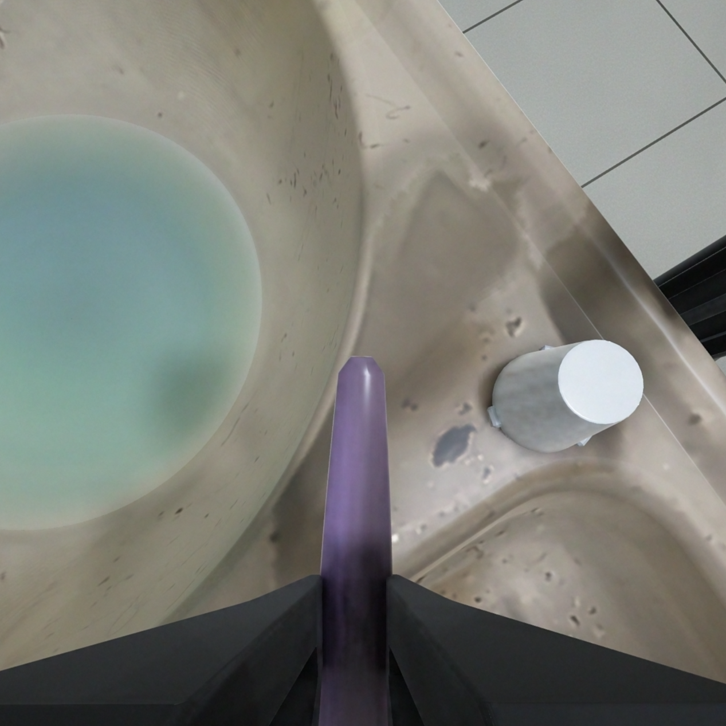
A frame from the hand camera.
From this vantage point, how far off is point (309, 249), in millimeters? Tell me briefly.
326 mm, roughly.
How far into the scene is the small cylinder near (537, 416), counting from the camera, in millimeters? Tell me briefly.
About 169 mm from the camera.
I'm wondering how far point (309, 249) is from the small cylinder near (537, 416). Use millimeters. Tell me briefly.
roughly 198 mm
What's the difference between how far point (537, 61) is and how far point (55, 556) is from the camera, in millimeters? Tell me briefly.
Close to 925 mm.
Between point (55, 617) and point (301, 223), what's closest to the camera? Tell me briefly.
Point (55, 617) is nearer.
